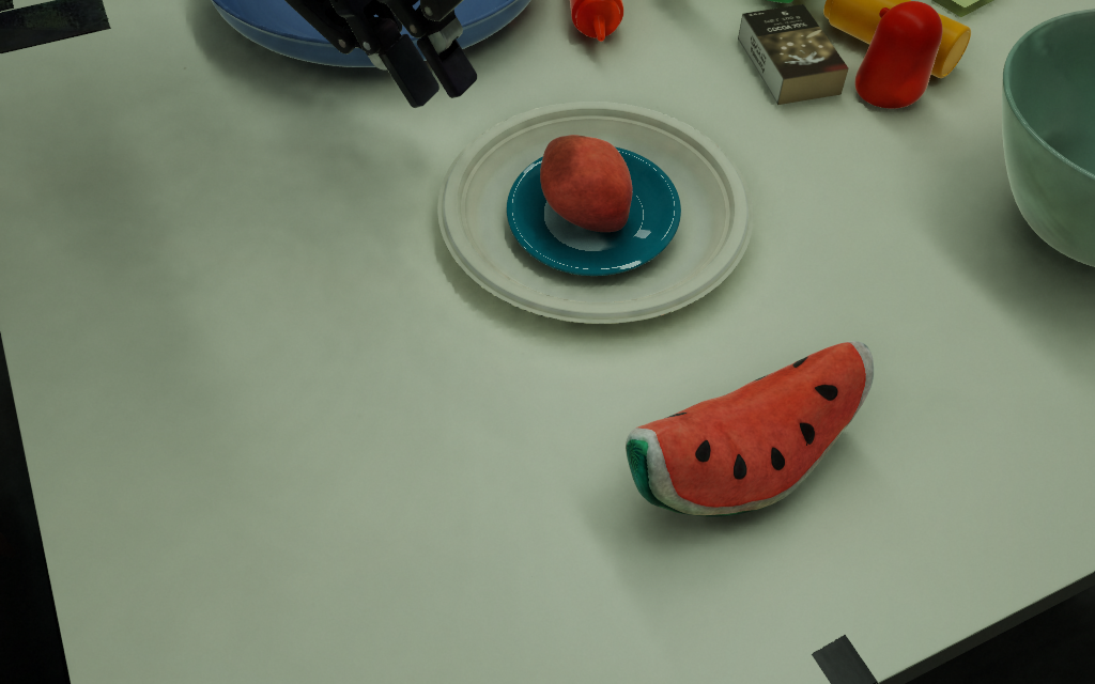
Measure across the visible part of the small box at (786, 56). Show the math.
Physical size ≈ 4.9 cm
Endpoints: (759, 73), (824, 34)
Apparent size = sqrt((824 - 759)^2 + (73 - 34)^2) = 76 px
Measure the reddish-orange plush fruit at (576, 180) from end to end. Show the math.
Physical size ≈ 5.1 cm
Endpoints: (540, 174), (631, 191)
Apparent size = sqrt((631 - 540)^2 + (191 - 174)^2) = 93 px
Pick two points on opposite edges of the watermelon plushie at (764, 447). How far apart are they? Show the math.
Physical size ≈ 5.4 cm
Endpoints: (740, 388), (785, 496)
Apparent size = sqrt((785 - 740)^2 + (496 - 388)^2) = 117 px
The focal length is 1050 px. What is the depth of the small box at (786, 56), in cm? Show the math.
Depth = focal length * physical size / apparent size = 1050 * 4.9 / 76 = 67.7 cm
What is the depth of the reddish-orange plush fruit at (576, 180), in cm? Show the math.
Depth = focal length * physical size / apparent size = 1050 * 5.1 / 93 = 57.6 cm
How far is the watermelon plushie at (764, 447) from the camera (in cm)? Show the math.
Depth = focal length * physical size / apparent size = 1050 * 5.4 / 117 = 48.5 cm
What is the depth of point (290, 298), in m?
0.572
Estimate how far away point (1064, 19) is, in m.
0.592
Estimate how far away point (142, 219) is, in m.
0.608
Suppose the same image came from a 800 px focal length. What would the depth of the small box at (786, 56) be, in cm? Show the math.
Depth = focal length * physical size / apparent size = 800 * 4.9 / 76 = 51.6 cm
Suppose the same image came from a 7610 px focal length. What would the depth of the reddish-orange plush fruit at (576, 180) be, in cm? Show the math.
Depth = focal length * physical size / apparent size = 7610 * 5.1 / 93 = 417.3 cm
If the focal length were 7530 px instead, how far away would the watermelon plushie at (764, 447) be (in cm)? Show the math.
Depth = focal length * physical size / apparent size = 7530 * 5.4 / 117 = 347.5 cm
